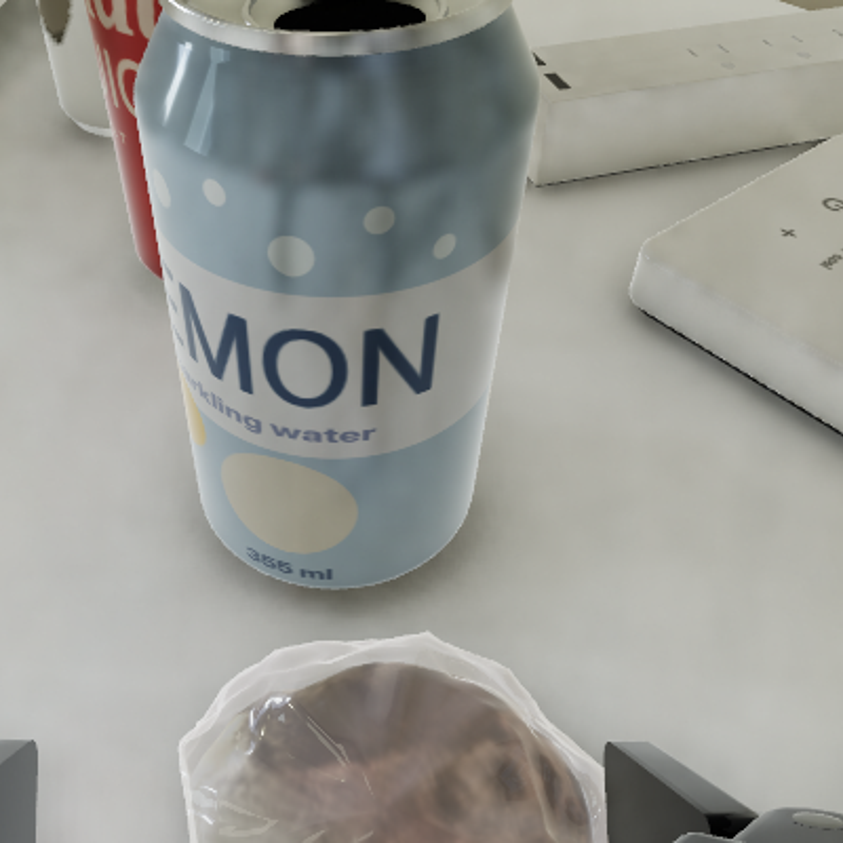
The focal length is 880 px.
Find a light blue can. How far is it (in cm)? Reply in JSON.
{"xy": [319, 146], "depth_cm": 11.9}
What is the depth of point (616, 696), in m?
0.181
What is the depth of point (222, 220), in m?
0.130
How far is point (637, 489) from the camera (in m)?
0.219
